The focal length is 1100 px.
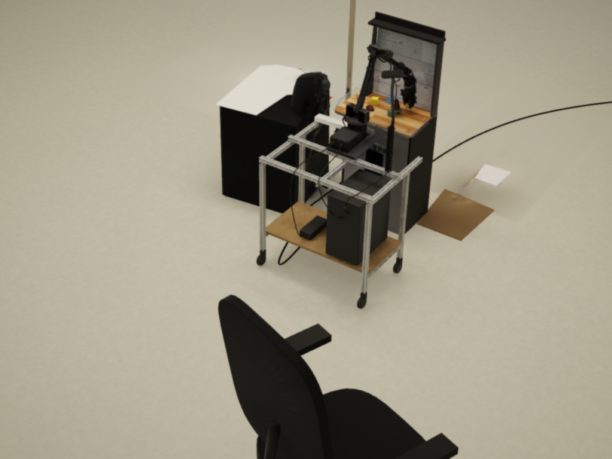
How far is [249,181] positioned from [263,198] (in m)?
0.544

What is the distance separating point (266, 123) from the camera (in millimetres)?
4965

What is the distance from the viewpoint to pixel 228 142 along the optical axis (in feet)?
16.829

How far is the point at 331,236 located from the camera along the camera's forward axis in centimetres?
458.3

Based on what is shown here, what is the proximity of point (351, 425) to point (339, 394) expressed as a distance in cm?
14.1

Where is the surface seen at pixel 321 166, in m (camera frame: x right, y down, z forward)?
(0.077, -0.308, 5.365)

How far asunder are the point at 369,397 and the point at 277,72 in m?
2.260

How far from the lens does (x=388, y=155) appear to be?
4.436m

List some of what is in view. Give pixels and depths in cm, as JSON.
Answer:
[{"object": "bag", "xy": [306, 88], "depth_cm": 494.0}]

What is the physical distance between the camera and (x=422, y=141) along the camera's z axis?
4.885 m

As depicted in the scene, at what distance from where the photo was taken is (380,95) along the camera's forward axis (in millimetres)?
5042

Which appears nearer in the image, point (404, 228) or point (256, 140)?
point (404, 228)

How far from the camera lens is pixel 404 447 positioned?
3.330 meters

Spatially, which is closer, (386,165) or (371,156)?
(386,165)

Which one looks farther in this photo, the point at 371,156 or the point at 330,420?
the point at 371,156

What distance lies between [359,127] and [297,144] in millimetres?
446

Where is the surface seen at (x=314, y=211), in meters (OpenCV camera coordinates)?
(0.039, -0.081, 4.915)

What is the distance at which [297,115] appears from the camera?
196.32 inches
